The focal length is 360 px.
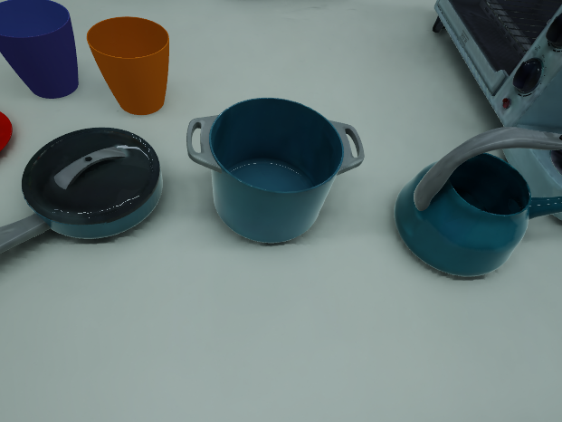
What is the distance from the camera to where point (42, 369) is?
0.839ft

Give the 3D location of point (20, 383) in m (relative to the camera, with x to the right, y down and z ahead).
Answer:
(-0.178, 0.118, 0.249)

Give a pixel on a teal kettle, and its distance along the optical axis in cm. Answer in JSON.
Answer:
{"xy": [471, 200], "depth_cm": 40.8}

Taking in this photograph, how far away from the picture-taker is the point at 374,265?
34.3 cm

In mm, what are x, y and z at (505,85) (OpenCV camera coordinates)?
(278, -155, 451)

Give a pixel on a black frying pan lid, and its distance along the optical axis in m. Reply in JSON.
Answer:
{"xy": [129, 166], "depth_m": 0.323}

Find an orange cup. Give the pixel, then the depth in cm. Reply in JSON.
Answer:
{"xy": [139, 77], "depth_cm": 36.8}

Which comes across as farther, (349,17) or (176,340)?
(349,17)

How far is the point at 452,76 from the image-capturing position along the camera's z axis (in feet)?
1.85

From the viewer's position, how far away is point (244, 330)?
29.1cm

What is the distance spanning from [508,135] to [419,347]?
18.1 cm

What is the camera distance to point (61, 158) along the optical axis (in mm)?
319

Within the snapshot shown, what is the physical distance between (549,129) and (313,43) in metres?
0.34

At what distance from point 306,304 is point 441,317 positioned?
0.12m

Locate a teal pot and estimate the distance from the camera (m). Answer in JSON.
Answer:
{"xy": [251, 170], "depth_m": 0.389}

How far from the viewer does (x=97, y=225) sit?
0.973ft

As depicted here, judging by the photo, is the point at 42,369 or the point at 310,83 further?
the point at 310,83

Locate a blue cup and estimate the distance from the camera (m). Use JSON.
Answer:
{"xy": [48, 59], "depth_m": 0.370}

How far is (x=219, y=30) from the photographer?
0.55 meters

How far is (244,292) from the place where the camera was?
310mm

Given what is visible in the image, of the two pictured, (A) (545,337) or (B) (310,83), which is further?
(B) (310,83)

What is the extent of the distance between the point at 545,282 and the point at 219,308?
1.039 ft
